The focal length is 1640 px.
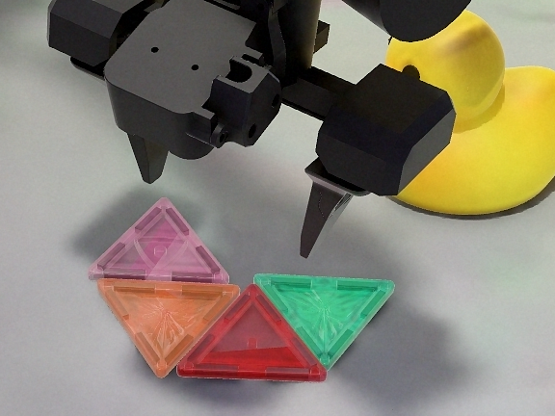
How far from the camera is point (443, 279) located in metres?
0.855

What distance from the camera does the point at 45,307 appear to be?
2.696 feet

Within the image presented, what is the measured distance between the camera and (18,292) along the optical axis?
829 millimetres

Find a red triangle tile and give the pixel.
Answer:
[249,336]

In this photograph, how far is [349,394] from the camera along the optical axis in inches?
31.03

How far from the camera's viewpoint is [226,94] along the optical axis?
65.5 cm

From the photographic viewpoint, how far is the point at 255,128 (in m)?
0.668

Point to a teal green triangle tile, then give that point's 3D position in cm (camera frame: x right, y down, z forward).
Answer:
(326, 299), at (2.5, 4.7, 83.0)

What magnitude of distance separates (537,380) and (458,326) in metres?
0.051

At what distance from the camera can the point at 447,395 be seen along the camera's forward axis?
2.597 ft

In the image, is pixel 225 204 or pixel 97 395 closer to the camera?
pixel 97 395

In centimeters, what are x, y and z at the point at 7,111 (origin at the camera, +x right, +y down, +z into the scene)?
(-15.5, -5.6, 94.4)

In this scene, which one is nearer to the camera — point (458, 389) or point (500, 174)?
point (458, 389)

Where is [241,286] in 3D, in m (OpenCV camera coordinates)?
(-0.019, 0.040, 0.842)

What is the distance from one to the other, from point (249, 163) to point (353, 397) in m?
0.184

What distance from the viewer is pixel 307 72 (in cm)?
72.5

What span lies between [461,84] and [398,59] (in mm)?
37

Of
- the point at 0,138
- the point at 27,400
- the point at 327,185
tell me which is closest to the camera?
the point at 327,185

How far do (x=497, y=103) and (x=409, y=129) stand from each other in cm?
21.1
